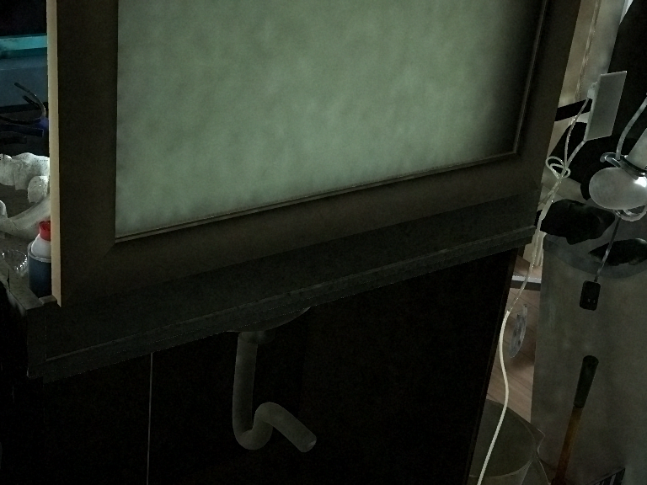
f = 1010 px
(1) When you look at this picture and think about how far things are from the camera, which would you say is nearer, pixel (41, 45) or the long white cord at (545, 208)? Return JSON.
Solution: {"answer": "long white cord at (545, 208)"}
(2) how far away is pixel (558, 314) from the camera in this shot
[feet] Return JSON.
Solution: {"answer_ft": 7.7}
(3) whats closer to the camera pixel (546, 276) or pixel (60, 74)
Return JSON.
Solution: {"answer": "pixel (60, 74)"}
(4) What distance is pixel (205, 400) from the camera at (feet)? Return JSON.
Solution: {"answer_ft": 7.0}
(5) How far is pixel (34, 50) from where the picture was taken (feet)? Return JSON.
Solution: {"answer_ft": 7.7}
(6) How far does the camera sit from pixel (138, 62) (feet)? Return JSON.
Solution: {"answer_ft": 3.7}
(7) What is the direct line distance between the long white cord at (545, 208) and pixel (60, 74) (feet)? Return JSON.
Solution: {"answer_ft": 3.3}
